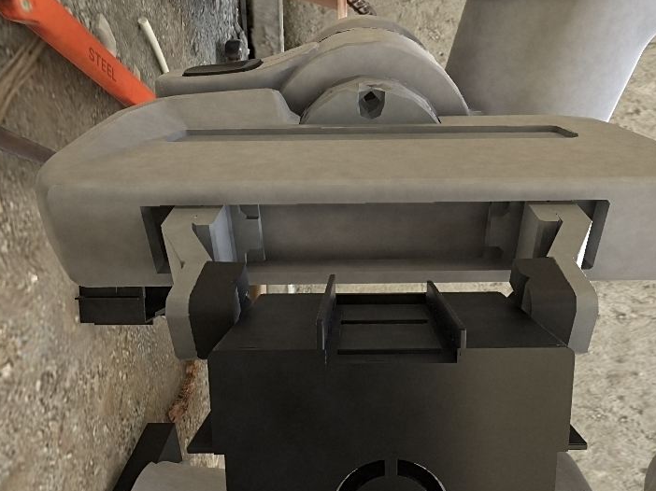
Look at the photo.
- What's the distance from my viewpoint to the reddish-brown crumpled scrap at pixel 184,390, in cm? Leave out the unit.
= 57.6
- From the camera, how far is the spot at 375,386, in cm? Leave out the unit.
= 9.0
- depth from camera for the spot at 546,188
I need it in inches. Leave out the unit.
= 5.7
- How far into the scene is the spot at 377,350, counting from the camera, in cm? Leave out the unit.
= 9.4
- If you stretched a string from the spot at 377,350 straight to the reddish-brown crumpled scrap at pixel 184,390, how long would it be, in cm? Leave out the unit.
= 52.9
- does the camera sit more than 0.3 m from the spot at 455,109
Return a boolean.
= False
